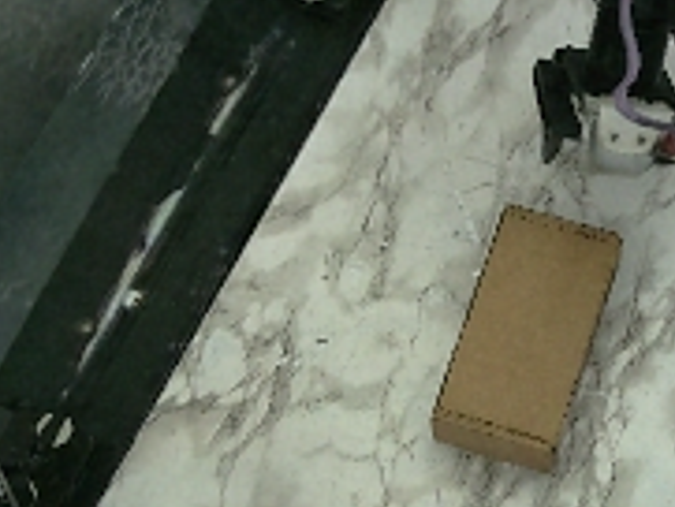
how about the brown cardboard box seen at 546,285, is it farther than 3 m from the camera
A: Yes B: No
B

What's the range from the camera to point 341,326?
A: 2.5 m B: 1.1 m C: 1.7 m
C

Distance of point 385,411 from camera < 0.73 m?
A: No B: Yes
A

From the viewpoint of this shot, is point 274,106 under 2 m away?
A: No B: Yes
B

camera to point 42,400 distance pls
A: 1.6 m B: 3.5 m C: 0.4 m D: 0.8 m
A

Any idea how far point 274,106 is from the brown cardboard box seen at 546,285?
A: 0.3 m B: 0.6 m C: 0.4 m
A

